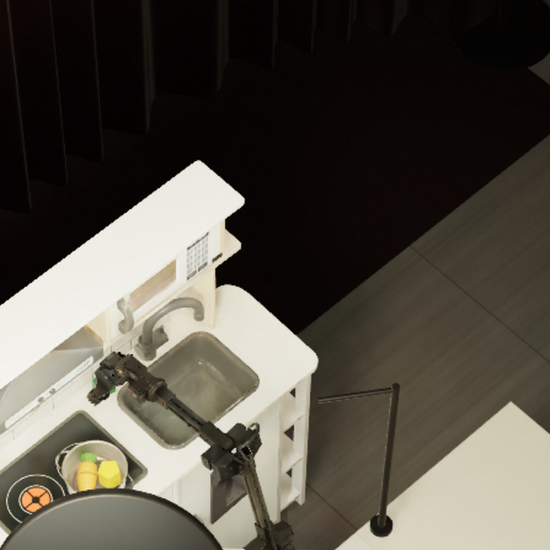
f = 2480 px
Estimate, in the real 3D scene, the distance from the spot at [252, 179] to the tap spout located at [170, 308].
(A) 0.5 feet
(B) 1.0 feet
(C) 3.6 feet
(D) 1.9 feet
C
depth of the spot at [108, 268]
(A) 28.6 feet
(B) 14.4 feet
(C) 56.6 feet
B
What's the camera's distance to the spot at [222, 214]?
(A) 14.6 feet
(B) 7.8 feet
A
